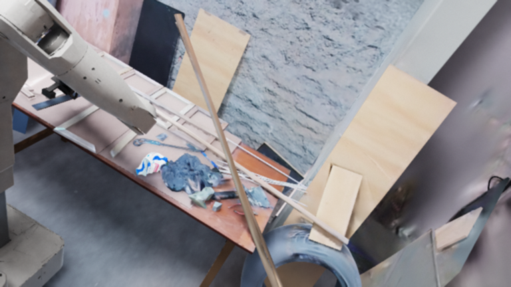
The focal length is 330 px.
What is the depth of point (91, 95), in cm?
86.7
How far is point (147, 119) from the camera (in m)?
1.039
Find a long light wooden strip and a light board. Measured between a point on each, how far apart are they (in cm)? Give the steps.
Long light wooden strip: at (310, 217), depth ≈ 155.8 cm
Light board: at (327, 211), depth ≈ 161.7 cm
Offset in the image plane ≈ 9.6 cm
Depth offset = 161.7 - 155.8 = 5.9 cm
Straight-line distance = √(offset in the image plane² + depth offset²) = √(9.6² + 5.9²) = 11.3 cm
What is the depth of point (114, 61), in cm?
187.6
